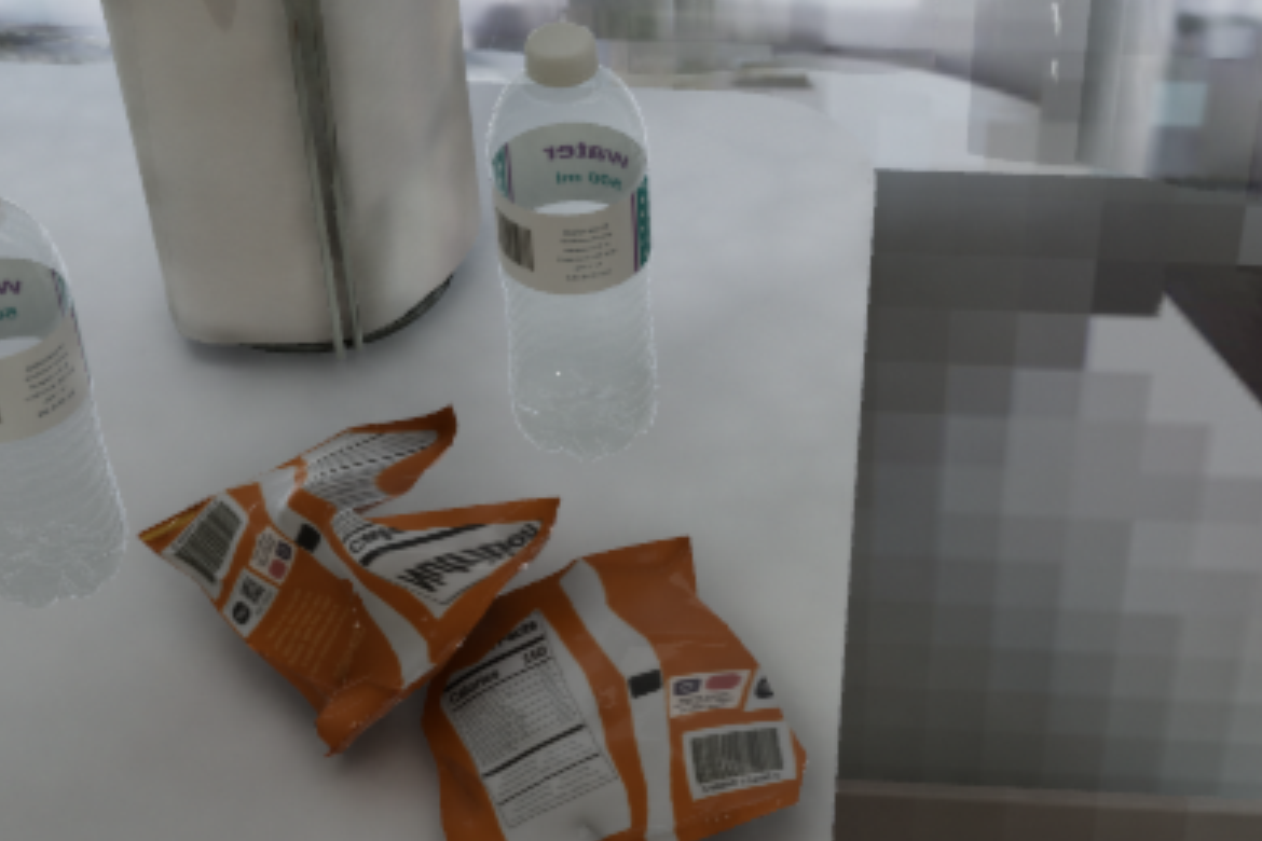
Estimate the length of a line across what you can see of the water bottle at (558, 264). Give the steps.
Physical span ≈ 6.2 cm
Edge pixels: (498, 270), (649, 257)
Apparent span = √((649 - 498)² + (270 - 257)²) = 152 px
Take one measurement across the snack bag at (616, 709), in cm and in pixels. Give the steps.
Physical span ≈ 12.6 cm
Edge pixels: (440, 779), (750, 656)
Apparent span = √((750 - 440)² + (779 - 656)²) = 334 px
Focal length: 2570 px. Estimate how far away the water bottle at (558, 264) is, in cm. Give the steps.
Depth = focal length × physical span / apparent span = 2570 × 6.2 / 152 = 104.8 cm
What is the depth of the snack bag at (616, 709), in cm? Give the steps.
Depth = focal length × physical span / apparent span = 2570 × 12.6 / 334 = 97.0 cm
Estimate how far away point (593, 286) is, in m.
1.031
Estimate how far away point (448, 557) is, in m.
0.980
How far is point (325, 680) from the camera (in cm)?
99.0
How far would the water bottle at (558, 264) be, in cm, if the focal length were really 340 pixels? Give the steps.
Depth = focal length × physical span / apparent span = 340 × 6.2 / 152 = 13.9 cm
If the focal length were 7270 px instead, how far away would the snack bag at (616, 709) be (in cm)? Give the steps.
Depth = focal length × physical span / apparent span = 7270 × 12.6 / 334 = 274.3 cm
